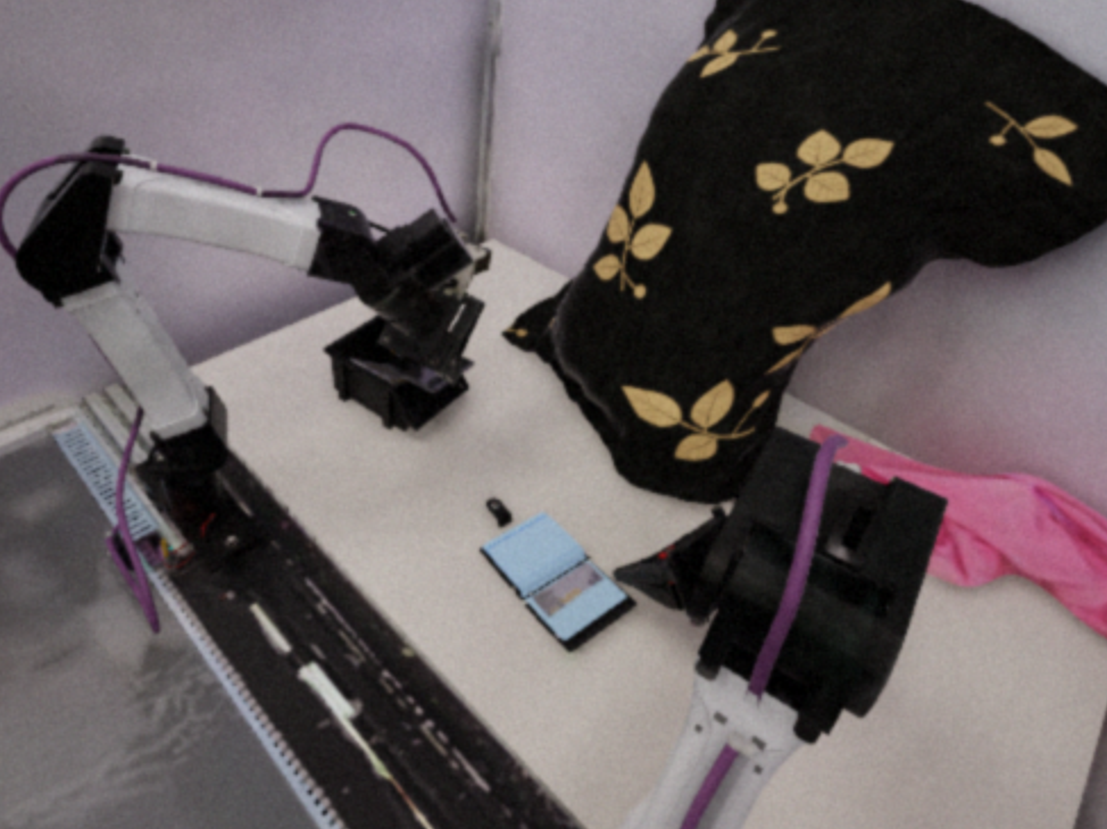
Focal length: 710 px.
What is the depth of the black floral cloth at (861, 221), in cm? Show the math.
Physical size ~ 64.7 cm
Opposite edges: (689, 501), (991, 13)
Size in pixels = sqrt((991 - 689)**2 + (501 - 13)**2) = 574 px
Depth = focal length * physical size / size in pixels = 710 * 64.7 / 574 = 80.0 cm
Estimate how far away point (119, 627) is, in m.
0.75
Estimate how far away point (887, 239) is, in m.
0.80
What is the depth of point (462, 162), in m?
1.37
